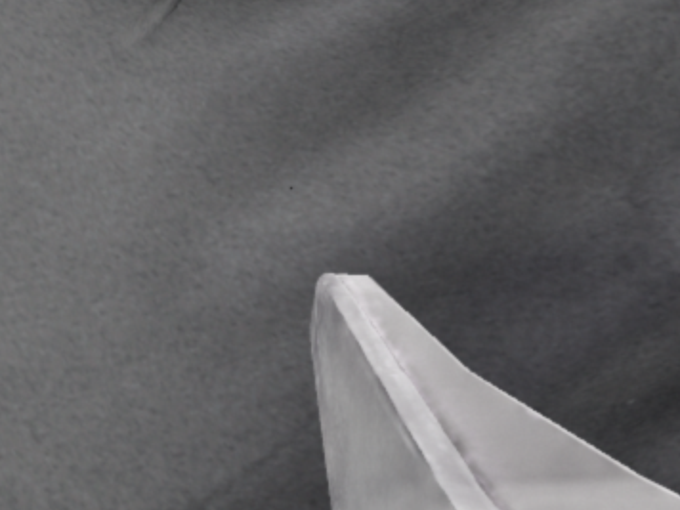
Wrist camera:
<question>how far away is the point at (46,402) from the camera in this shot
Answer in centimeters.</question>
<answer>24.1</answer>
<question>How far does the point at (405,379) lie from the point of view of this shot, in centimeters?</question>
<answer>11.0</answer>
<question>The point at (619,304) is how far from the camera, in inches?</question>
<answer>9.8</answer>
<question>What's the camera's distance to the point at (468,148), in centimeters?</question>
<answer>24.3</answer>
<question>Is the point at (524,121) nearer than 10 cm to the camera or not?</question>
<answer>No.</answer>
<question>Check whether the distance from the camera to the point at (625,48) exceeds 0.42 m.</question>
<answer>No.</answer>
